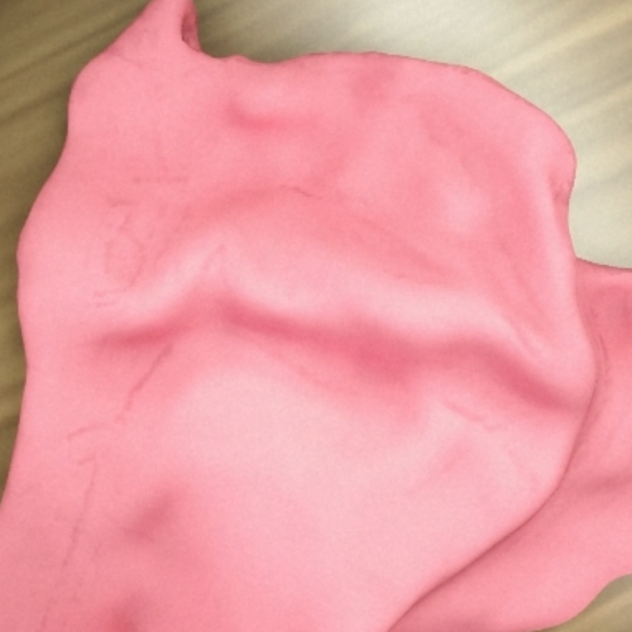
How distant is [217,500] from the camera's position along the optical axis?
292mm

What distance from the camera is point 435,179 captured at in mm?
298

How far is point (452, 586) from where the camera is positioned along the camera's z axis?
0.312 metres

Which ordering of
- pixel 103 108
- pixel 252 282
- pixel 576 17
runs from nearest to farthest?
pixel 252 282, pixel 103 108, pixel 576 17

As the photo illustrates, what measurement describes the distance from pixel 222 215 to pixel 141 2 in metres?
0.082

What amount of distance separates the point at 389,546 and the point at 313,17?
15.8cm

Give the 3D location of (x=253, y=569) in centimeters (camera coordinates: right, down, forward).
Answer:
(-1.6, 6.7, 29.4)

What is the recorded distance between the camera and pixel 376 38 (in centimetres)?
33.5

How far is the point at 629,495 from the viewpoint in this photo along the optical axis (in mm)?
327

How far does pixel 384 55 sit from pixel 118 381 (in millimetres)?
117

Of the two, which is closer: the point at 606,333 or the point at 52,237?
the point at 52,237

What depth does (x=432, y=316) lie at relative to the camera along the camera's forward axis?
269mm

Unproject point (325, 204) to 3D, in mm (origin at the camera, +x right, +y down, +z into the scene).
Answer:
(2, -31, 305)

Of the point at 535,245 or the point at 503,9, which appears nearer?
the point at 535,245

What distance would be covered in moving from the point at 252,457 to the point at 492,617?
0.092 meters

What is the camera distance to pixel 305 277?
0.280 m

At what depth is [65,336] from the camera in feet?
0.947
